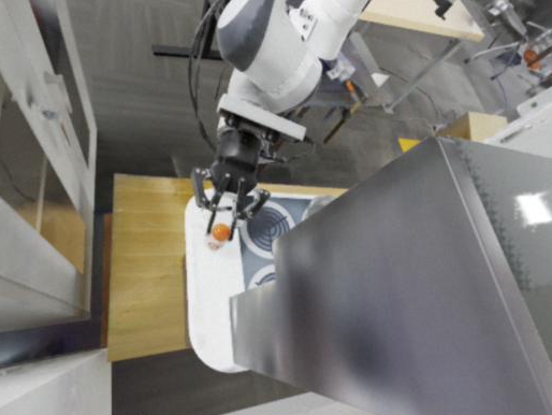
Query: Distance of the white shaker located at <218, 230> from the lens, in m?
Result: 0.394 metres
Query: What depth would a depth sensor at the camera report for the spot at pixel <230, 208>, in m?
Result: 0.486 metres
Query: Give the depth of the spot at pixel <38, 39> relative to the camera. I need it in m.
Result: 0.562 metres
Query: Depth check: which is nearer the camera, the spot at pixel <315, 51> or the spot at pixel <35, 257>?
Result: the spot at pixel <35, 257>
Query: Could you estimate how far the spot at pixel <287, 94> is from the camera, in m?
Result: 0.437 metres
